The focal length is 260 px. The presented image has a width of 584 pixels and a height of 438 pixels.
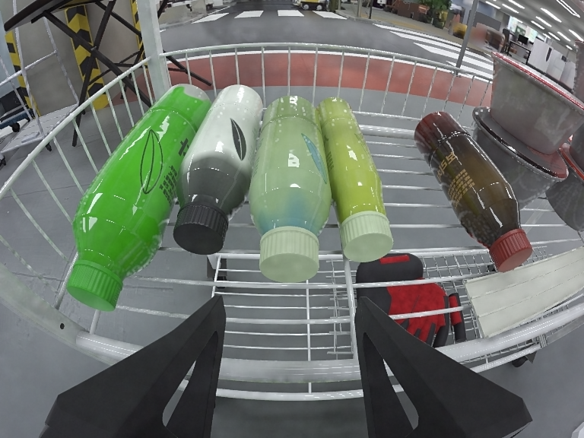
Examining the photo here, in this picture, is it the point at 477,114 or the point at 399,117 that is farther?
the point at 399,117

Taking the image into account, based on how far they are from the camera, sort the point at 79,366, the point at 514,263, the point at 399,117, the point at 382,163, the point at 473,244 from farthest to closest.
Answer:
the point at 382,163
the point at 473,244
the point at 79,366
the point at 399,117
the point at 514,263

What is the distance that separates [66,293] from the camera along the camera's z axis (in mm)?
497

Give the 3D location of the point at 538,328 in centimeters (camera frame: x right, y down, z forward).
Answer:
(18.3, 8.1, 12.3)

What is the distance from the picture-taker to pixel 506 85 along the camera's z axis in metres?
0.16

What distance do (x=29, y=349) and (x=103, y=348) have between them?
2.188ft

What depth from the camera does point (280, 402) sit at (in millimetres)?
395

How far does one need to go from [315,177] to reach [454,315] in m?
0.38

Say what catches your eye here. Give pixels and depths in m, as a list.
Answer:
- pale green plastic bottle [297,132]: 0.175 m
- noodle cup [538,125]: 0.147 m
- white rack [105,352]: 0.117 m
- bright green container [124,204]: 0.123 m
- off-white strip [491,293]: 0.142 m

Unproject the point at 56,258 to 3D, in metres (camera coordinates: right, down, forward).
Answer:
(-0.703, 0.117, 0.562)

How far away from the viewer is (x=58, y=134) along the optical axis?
1.08 meters

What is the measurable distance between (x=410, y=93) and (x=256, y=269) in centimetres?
141.8

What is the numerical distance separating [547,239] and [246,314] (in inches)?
40.78

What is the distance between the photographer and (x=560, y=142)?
14.6 cm

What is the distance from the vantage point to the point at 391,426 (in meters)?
0.07

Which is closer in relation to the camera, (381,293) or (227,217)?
(227,217)

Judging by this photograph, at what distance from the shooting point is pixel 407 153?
90.6 cm

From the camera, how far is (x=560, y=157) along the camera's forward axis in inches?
6.64
